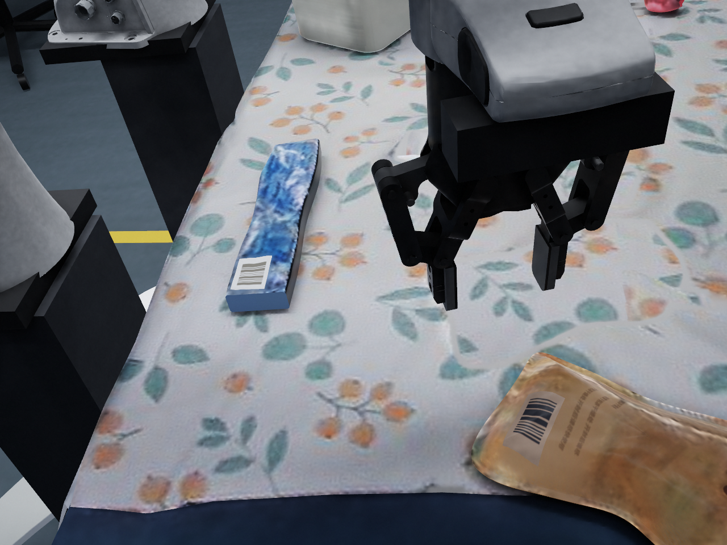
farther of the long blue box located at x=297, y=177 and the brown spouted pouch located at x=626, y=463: The long blue box.
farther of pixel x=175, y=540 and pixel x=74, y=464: Pixel x=74, y=464.
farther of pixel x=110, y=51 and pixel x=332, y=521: Pixel x=110, y=51.
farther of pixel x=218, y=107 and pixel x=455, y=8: Pixel x=218, y=107.
